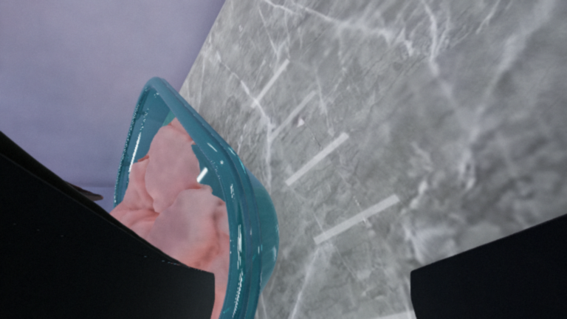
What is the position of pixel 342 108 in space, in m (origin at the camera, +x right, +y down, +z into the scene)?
(0.048, -0.042, 0.159)

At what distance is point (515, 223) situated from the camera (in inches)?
3.62

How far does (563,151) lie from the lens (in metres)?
0.086

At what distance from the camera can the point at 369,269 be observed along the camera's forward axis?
13.1cm

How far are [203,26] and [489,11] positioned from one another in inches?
15.07

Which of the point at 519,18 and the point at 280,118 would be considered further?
the point at 280,118

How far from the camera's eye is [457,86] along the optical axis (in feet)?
0.370

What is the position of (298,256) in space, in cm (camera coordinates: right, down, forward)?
(1.3, 8.4, 16.8)

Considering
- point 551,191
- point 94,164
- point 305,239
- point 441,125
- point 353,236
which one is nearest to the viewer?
point 551,191

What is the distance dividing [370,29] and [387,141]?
0.091 meters

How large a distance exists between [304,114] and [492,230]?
14.4 cm

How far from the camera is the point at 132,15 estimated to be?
0.300 m

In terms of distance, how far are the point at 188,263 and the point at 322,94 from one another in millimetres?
232

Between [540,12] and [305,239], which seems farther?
[305,239]

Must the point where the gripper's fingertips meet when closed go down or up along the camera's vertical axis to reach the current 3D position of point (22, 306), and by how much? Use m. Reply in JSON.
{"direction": "up", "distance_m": 0.023}

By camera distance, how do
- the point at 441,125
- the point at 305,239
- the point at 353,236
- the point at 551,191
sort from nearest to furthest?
the point at 551,191, the point at 441,125, the point at 353,236, the point at 305,239

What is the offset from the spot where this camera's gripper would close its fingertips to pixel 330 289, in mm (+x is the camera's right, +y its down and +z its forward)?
(25, 60, 80)

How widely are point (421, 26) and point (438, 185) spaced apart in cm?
10.4

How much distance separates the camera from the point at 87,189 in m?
0.526

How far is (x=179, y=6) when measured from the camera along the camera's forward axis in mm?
313

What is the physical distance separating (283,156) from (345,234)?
90 millimetres

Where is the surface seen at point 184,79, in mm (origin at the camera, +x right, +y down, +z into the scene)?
(-206, -166, 406)

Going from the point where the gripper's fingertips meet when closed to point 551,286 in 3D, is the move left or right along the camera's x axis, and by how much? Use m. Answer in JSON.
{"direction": "right", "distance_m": 0.034}

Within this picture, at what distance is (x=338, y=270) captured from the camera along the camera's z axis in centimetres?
14.4

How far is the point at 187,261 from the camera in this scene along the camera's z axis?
0.721 feet

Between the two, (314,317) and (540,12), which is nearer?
(540,12)

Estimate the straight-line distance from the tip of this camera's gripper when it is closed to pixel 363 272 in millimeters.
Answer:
89
